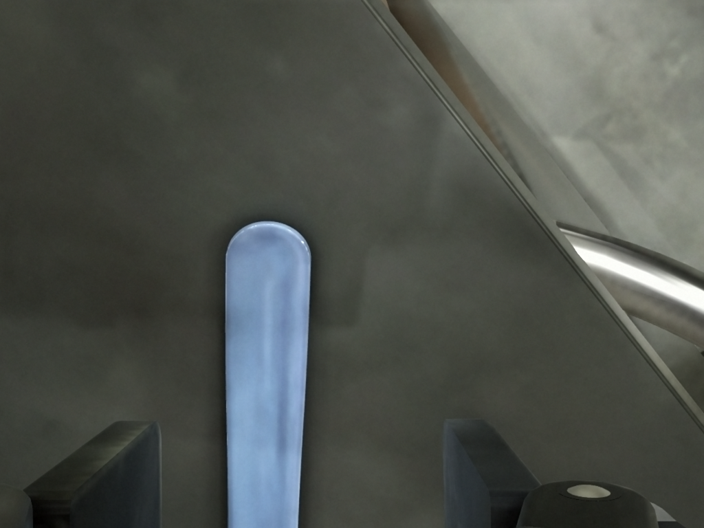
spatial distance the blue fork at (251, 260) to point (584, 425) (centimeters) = 8.1
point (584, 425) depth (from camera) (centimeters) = 18.3
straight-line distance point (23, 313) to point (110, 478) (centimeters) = 8.2
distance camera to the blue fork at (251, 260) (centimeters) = 16.2
